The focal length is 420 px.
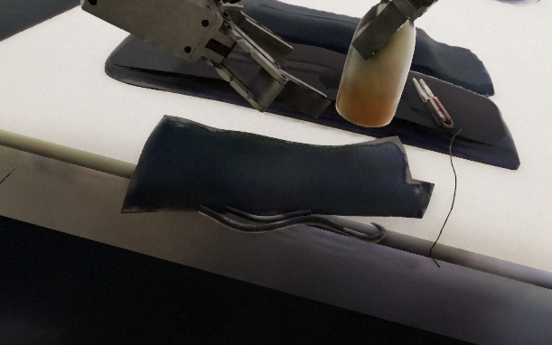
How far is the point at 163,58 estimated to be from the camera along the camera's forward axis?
0.58 meters

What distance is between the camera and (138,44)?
23.95 inches

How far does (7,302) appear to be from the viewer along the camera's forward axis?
110.0 cm

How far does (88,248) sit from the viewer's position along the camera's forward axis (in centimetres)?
123.7

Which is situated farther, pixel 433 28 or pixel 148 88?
pixel 433 28

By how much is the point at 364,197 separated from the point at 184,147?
0.658ft

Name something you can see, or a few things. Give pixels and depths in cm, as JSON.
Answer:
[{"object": "red thread snips", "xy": [431, 99], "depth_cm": 55.4}, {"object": "black fabric panel", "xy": [470, 112], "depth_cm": 57.6}]

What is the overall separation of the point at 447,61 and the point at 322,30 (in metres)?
0.23

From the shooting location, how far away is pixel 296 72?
564 mm

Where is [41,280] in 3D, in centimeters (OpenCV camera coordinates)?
(-61.5, 28.0, 115.1)

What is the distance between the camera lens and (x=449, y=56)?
719 millimetres

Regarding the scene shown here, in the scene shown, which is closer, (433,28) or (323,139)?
(323,139)

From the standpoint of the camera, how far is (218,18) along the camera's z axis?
29.0 cm

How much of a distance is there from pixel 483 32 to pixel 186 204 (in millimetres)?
789

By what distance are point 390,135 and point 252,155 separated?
0.651 ft

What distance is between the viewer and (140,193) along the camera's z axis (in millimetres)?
419

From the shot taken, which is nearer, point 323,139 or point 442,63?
point 323,139

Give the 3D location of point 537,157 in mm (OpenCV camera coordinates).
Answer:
(363, -22, 565)
